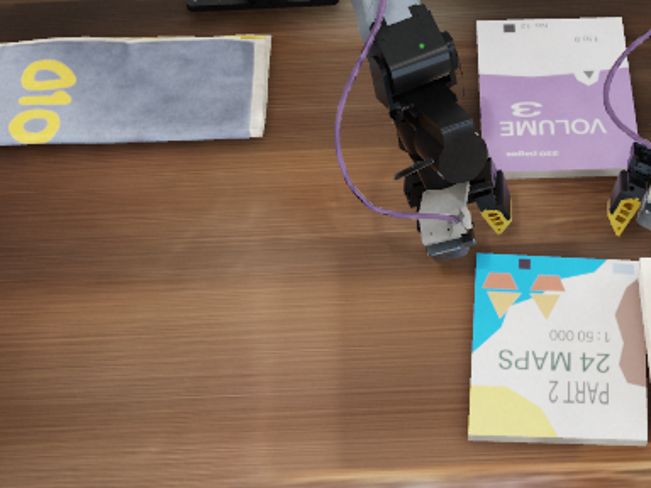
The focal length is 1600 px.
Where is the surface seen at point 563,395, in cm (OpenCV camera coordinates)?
(24.8, 15.8, 166.6)

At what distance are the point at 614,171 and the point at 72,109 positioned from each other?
26.17 inches

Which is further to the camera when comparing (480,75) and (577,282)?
(480,75)

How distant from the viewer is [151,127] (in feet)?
6.400

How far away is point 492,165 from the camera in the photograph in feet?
5.713

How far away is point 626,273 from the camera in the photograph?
176.2cm

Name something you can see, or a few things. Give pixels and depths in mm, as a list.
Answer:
- grey-blue towel (39, 97): 2001 mm

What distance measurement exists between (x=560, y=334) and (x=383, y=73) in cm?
34.1

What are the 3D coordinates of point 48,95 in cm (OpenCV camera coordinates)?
(-34.4, -18.4, 200.1)

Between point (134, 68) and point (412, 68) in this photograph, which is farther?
point (134, 68)

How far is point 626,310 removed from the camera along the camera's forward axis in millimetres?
1730

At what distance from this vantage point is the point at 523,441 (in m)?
1.646

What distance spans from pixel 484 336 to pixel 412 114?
0.258 metres

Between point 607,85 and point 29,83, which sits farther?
point 29,83

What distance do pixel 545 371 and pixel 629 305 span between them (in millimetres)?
129

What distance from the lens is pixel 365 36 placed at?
1.664 metres

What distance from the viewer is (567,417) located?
164.9 cm

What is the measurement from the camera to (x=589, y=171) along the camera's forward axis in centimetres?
186.5
